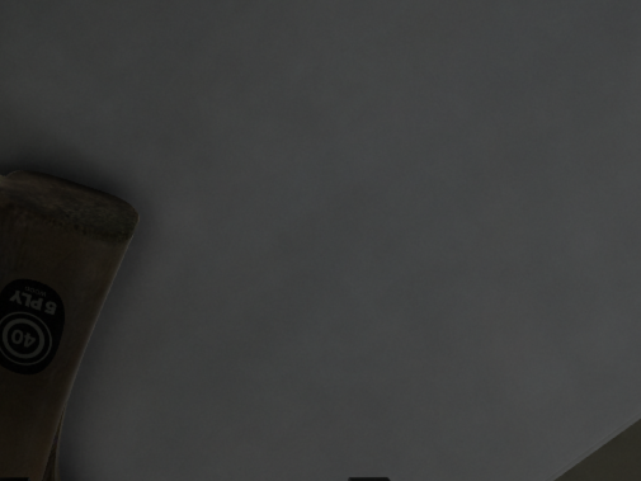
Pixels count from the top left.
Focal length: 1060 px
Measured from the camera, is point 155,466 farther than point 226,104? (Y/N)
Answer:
Y
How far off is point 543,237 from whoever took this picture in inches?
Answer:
It's 9.9 inches away.
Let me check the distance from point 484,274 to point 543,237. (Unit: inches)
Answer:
That's roughly 0.6 inches.
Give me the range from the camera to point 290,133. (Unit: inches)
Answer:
About 9.5 inches from the camera.
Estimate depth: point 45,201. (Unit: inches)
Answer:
Point 45,201 sits about 9.0 inches away.
